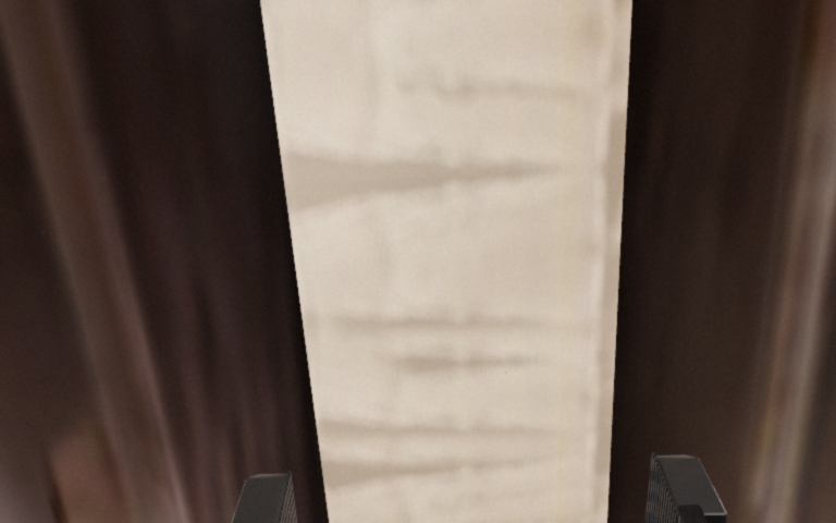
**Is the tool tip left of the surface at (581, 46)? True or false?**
true

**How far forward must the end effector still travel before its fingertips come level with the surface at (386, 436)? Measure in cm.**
1.4cm

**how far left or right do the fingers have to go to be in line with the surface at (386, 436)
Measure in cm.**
left: 1.7cm

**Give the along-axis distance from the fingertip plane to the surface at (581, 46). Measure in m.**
0.015m

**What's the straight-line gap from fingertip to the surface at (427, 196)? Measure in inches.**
2.4in

